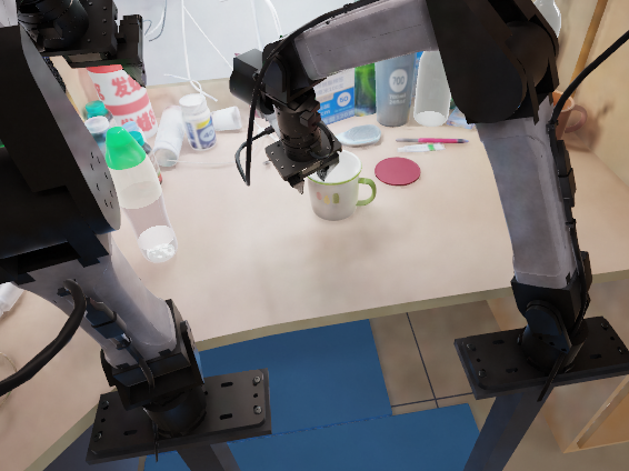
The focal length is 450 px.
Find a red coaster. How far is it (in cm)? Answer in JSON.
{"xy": [406, 167], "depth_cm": 89.0}
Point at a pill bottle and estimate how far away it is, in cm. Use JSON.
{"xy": [198, 133], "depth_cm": 93.4}
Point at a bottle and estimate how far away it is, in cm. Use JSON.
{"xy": [138, 198], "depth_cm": 63.4}
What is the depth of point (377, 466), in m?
1.165
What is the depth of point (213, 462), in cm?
61.5
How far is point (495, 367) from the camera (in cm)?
56.4
